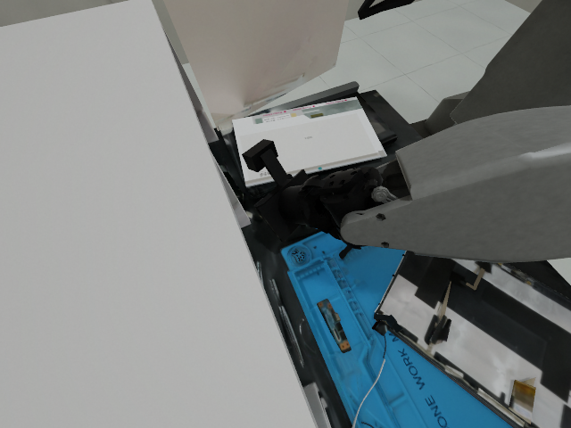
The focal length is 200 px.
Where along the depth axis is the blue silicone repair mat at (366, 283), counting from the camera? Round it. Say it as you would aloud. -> thirty-five centimetres
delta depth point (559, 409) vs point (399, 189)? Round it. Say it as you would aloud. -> five centimetres
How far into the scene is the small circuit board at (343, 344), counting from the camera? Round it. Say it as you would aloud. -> thirty-one centimetres
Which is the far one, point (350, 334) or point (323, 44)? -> point (323, 44)
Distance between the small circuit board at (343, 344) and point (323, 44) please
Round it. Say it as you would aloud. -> sixty-nine centimetres
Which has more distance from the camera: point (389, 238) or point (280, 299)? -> point (280, 299)
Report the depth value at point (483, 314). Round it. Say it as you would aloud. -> thirty-two centimetres
